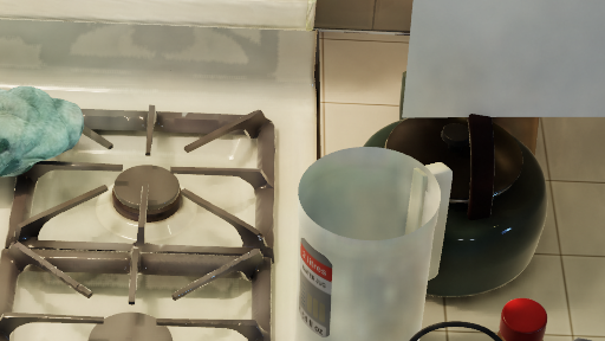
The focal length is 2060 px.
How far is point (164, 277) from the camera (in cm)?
205.6
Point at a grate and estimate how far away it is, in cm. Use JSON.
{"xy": [257, 178], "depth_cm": 211.0}
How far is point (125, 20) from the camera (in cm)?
213.6
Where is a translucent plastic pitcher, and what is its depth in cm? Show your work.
Pixel: (359, 322)
Edges: (297, 263), (427, 282)
Apparent size = sqrt((427 - 297)**2 + (282 - 263)**2) = 131 px
Actual size ~ 11.7 cm
Depth = focal length * actual size / apparent size = 2060 * 11.7 / 131 = 184.0 cm
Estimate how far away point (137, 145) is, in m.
2.201
